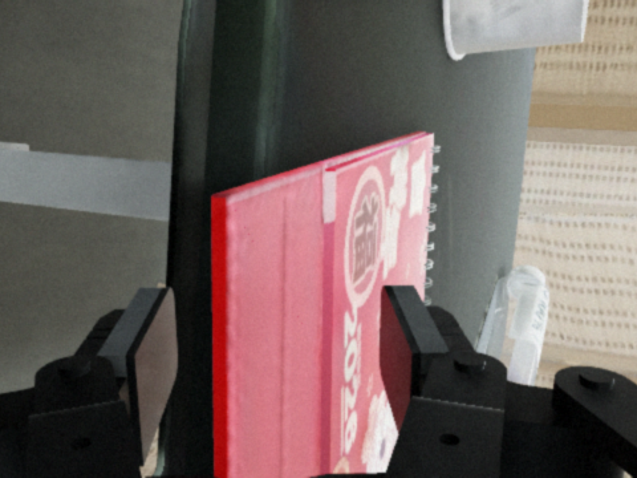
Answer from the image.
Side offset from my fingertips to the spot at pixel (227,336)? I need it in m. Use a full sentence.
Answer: In the left-right direction, the spot at pixel (227,336) is displaced from the claw by 0.014 m to the left.
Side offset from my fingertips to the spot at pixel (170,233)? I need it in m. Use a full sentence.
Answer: In the left-right direction, the spot at pixel (170,233) is displaced from the claw by 0.033 m to the left.
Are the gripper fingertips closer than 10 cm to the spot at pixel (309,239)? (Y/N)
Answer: Y.
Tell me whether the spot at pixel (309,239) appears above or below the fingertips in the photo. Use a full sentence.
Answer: The spot at pixel (309,239) appears above the fingertips in the photo.
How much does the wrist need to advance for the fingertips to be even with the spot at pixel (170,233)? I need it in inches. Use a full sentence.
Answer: In the gripper's forward direction, the gap from the tips to the spot at pixel (170,233) measures 2.2 in.
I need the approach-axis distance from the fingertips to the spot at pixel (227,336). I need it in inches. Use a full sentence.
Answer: Along the gripper's pointing direction, the spot at pixel (227,336) lies ahead of the fingertips by 1.1 in.
